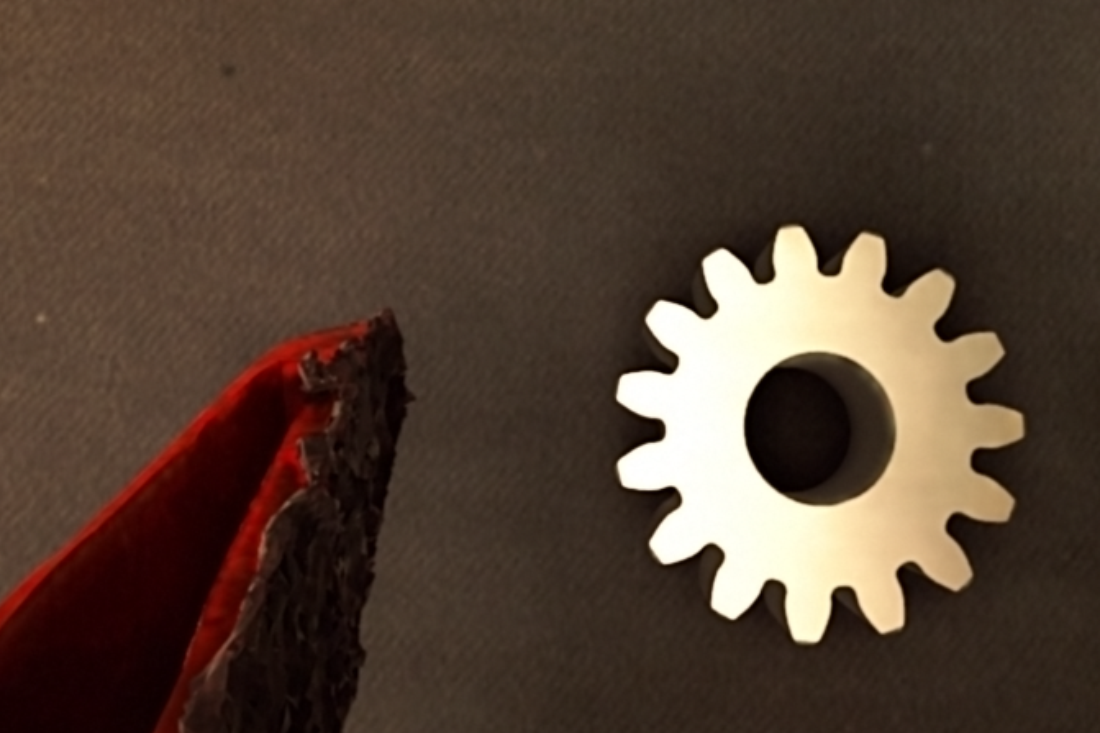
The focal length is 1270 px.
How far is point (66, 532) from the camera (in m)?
0.153
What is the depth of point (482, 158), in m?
0.161
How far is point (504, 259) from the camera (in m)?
0.159
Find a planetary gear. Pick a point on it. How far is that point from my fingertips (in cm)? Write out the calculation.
Where the fingertips would meet: pixel (845, 411), depth ≈ 10.5 cm
Planetary gear: pixel (879, 332), depth ≈ 13.1 cm
Forward = object depth − fingertip depth = 13.1 − 10.5 = 2.6 cm
Right of the fingertips ≈ 0.8 cm
Down from the fingertips ≈ -0.4 cm
Distance = √(forward² + right² + down²) = √(2.6² + 0.8² + (-0.4)²) = 2.7 cm
